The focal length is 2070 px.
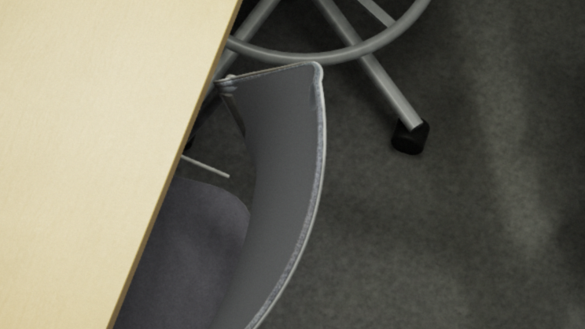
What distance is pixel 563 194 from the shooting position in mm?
3617

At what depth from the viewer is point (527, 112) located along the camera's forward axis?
368.5cm

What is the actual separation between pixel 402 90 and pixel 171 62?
3.908ft

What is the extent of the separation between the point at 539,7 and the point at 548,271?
20.69 inches

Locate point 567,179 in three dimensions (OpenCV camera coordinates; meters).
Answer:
(0.482, 0.027, 3.629)

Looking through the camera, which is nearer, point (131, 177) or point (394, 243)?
point (131, 177)

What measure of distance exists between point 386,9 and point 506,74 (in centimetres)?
25.0

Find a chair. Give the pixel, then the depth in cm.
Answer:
(412,134), 359.2 cm

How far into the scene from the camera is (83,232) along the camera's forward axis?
244.4 cm

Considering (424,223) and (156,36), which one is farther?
(424,223)

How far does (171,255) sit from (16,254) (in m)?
0.337

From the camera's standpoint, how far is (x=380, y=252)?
3.548m

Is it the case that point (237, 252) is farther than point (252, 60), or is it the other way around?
point (252, 60)

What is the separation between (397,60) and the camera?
3.717m

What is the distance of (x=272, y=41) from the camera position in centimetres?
372.1

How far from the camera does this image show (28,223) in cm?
244.6

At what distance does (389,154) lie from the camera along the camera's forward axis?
3632 mm

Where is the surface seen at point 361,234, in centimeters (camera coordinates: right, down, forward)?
(11.8, 12.1, 356.1)
